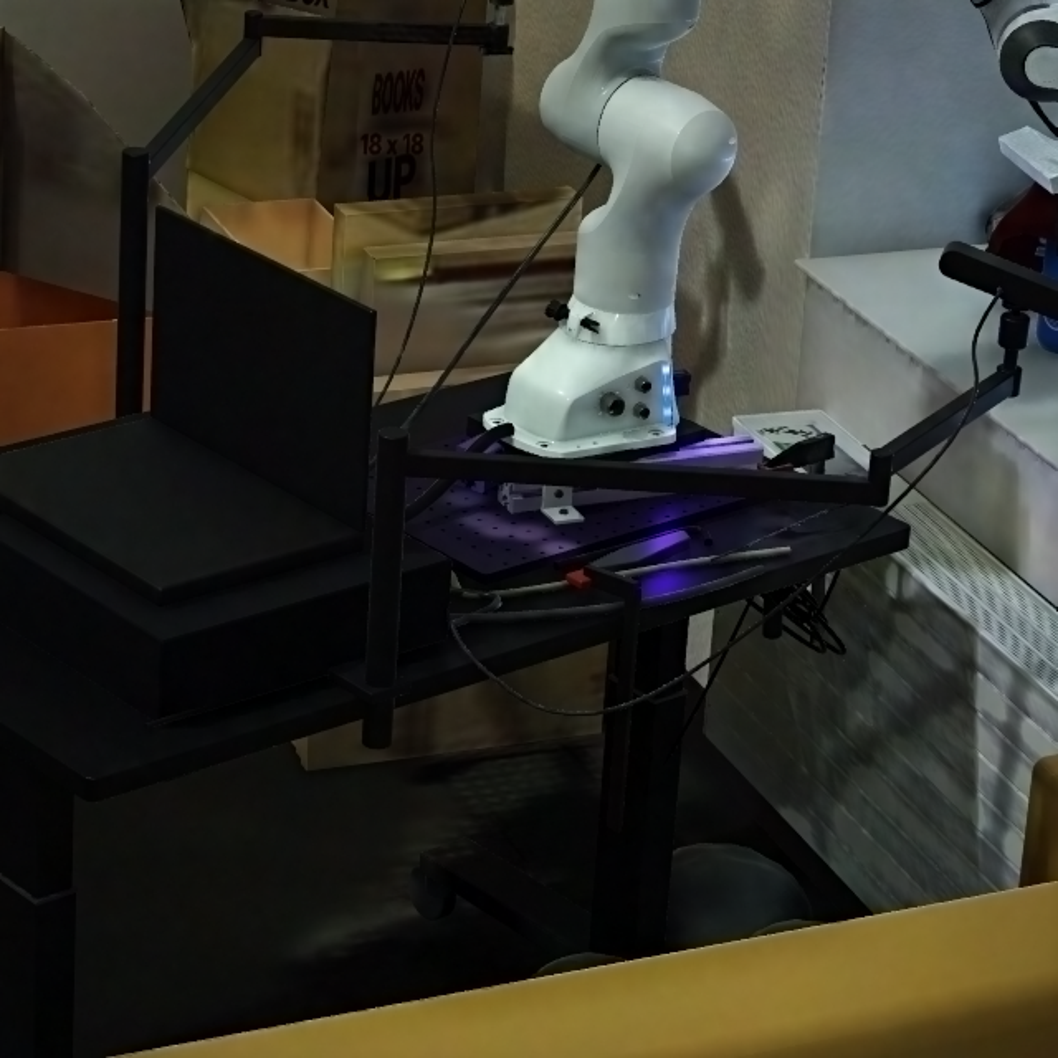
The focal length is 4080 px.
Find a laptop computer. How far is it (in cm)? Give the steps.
Position in the image: (276, 341)
Edges: (129, 588), (316, 281)
Span in the image = √((316 − 129)² + (588 − 281)²) = 359 px
Physical span ≈ 36.0 cm
Distance = focal length × physical span / span in the image = 4080 × 36.0 / 359 = 409.1 cm
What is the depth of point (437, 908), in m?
5.054
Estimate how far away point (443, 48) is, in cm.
582.5
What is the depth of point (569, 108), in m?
4.338
